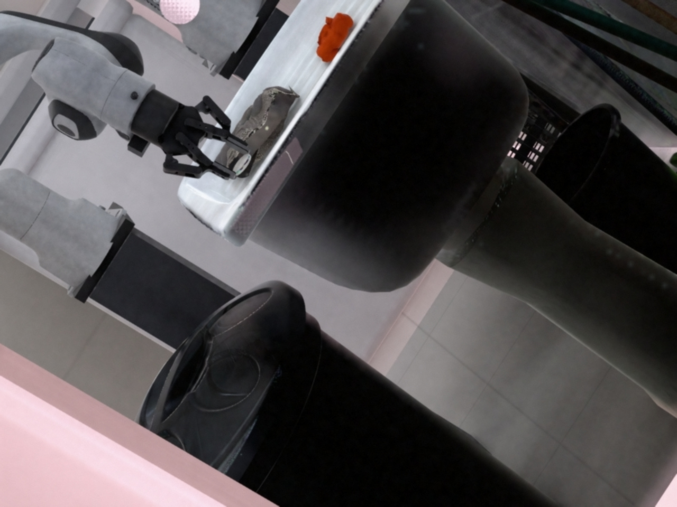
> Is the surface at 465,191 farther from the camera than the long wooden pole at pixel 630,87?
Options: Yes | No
No
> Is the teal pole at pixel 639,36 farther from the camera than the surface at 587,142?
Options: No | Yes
No
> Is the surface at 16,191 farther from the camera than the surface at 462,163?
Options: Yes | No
Yes
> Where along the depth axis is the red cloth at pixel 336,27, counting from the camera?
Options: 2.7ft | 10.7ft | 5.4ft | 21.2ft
10.7ft
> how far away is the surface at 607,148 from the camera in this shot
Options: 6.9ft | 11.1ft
11.1ft
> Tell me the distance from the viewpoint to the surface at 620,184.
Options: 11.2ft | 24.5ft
11.2ft
